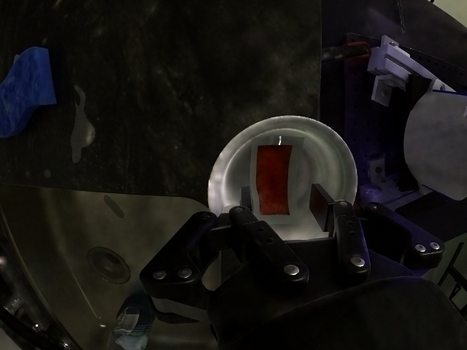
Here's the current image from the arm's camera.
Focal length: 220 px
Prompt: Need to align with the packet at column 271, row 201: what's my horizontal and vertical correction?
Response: Left by 0.2 cm / down by 1.9 cm.

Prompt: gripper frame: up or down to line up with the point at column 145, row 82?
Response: Up.

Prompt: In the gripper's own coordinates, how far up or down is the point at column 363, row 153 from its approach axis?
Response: Up by 0.3 cm.

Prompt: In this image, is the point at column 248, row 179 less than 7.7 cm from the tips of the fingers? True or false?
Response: True.

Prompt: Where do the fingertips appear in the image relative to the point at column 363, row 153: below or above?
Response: Below.

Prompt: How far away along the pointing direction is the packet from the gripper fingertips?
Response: 2.9 cm.

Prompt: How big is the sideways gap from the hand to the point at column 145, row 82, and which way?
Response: Left by 11.6 cm.

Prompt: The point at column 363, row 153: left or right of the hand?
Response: Right.

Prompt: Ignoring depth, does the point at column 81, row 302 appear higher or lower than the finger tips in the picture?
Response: Lower.

